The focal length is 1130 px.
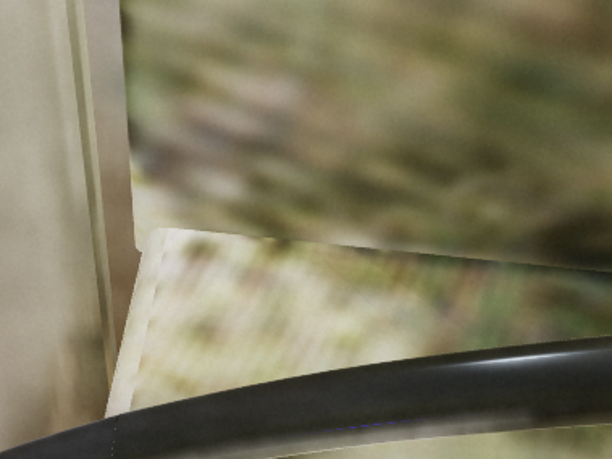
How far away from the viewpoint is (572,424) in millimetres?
110

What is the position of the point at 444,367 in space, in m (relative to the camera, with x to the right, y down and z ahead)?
(0.014, 0.014, 0.114)

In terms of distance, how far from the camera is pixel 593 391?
4.21 inches

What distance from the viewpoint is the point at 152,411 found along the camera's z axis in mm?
130

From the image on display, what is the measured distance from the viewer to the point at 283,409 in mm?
121

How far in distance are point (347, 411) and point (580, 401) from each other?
0.023m

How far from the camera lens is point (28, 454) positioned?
0.458 feet

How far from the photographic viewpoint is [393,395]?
115mm

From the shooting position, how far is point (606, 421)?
0.357 feet

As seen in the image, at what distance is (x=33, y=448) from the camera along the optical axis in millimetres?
140

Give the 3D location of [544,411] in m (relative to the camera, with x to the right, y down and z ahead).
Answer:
(0.023, 0.017, 0.109)

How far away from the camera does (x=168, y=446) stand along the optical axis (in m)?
0.126

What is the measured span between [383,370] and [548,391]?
1.7 centimetres

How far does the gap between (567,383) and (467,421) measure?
10mm

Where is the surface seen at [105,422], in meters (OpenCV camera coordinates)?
(-0.024, 0.023, 0.134)
